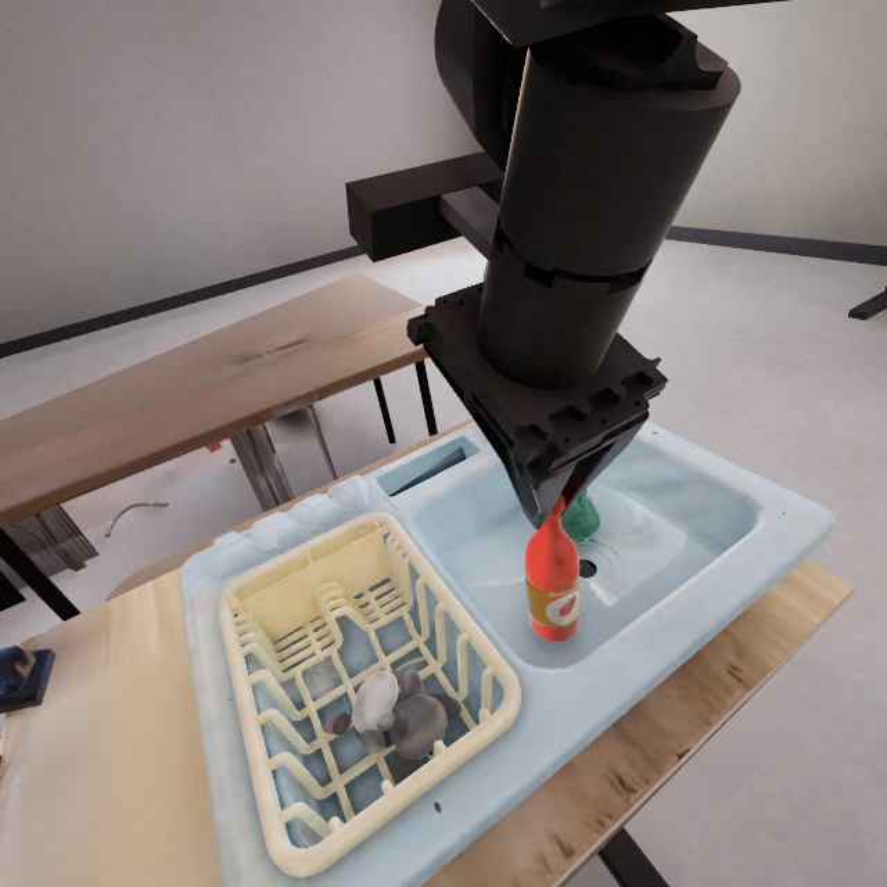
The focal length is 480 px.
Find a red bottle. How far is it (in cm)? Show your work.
Pixel: (549, 610)
Endpoints: (523, 567), (578, 567)
Size in the image = 578 - 523 = 55 px
Real size ≈ 3.2 cm
Depth = focal length · real size / size in the image = 480 · 3.2 / 55 = 27.9 cm
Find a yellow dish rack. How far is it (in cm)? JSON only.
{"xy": [323, 581], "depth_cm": 34.1}
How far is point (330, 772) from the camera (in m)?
0.272
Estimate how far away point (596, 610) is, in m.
0.341
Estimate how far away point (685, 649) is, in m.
0.254
